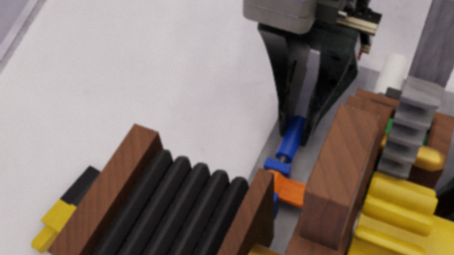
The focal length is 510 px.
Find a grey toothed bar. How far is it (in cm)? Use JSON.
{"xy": [402, 152], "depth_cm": 15.6}
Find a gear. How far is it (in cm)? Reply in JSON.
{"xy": [402, 212], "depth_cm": 14.8}
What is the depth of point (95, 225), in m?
0.224
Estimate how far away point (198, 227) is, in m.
0.229
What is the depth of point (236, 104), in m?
0.477
